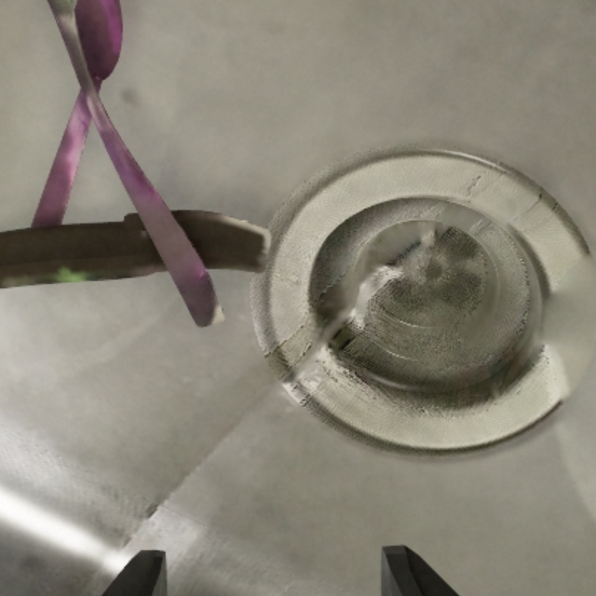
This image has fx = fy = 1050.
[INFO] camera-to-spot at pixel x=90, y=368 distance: 41.7cm
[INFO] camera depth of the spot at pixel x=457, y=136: 35.2cm
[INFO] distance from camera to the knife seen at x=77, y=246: 38.0cm
